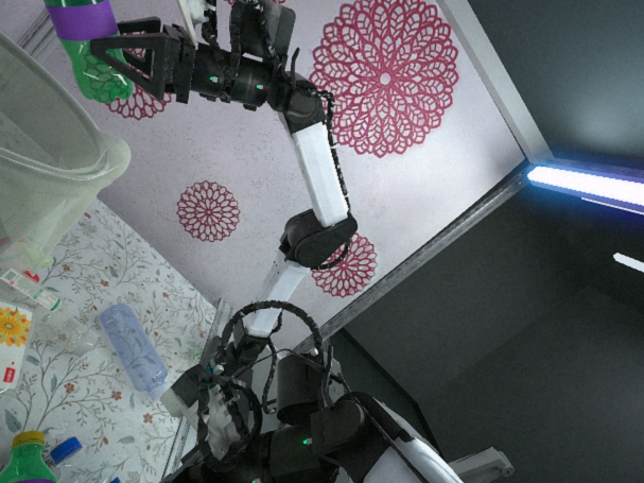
The distance from the camera to the green plastic bottle at (70, 15) comes out to 374mm.
The camera is separated from the large translucent container at (25, 116) by 460mm.
Along the camera's viewing axis, the spot at (313, 225) is 665mm out.
Judging by eye, the spot at (208, 63) is 459mm from the camera.
Between the spot at (2, 327) and the spot at (55, 381), the nearer to the camera turns out to be the spot at (2, 327).
The 3D distance between the spot at (313, 225) and the large translucent container at (25, 116) comes to 432mm.
The distance between the lens and the spot at (501, 135) is 1058mm.
Seen from the camera, the spot at (244, 282) lies at a depth of 1091mm.
